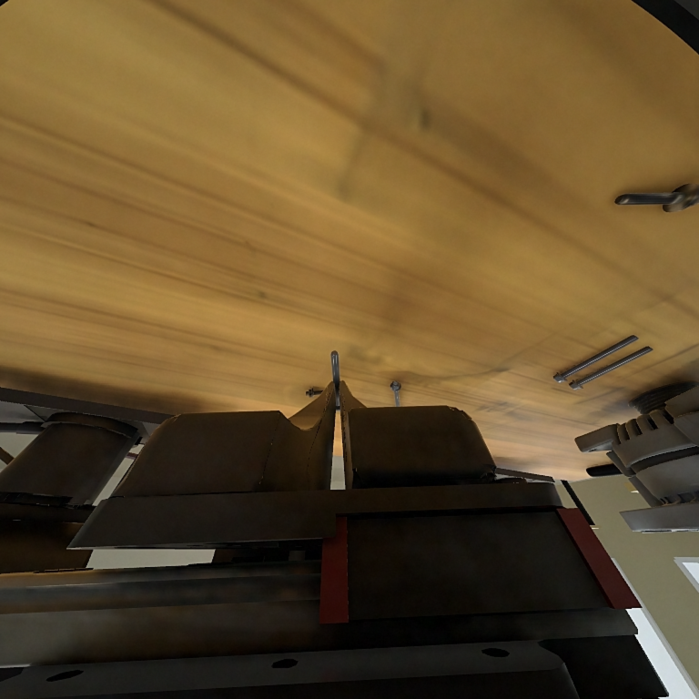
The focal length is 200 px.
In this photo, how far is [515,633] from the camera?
0.022 meters

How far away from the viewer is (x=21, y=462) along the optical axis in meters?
0.156

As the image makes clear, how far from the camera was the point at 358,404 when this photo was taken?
93 millimetres

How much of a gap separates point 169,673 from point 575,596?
39 mm

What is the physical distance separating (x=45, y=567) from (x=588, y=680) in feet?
0.886

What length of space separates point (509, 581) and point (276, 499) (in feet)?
0.086

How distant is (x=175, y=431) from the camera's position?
31 millimetres

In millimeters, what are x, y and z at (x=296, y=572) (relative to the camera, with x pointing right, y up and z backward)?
(-6, -27, -25)

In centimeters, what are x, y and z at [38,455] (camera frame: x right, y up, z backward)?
(-24.2, -8.3, -16.0)

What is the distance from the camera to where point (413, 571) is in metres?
0.022

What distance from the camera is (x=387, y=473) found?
27 millimetres

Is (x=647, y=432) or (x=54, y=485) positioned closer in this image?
(x=54, y=485)

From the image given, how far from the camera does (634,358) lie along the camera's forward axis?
17.6 centimetres

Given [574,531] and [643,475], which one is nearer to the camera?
[574,531]

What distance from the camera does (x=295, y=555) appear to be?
6.3cm

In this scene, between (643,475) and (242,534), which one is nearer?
(242,534)
